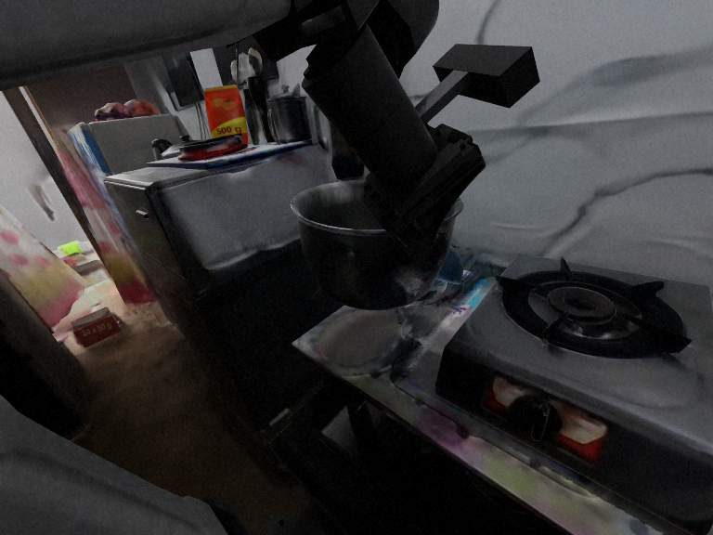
[request] Camera-to-board located at column 240, row 158 range? Measure in cm.
[reply] 74.1
[request] Camera-to-stove pan support located at column 665, row 319 range? Measure in cm.
[reply] 40.4
[request] Camera-to-lidded metal container located at column 289, row 124 range? Measure in cm.
[reply] 84.4
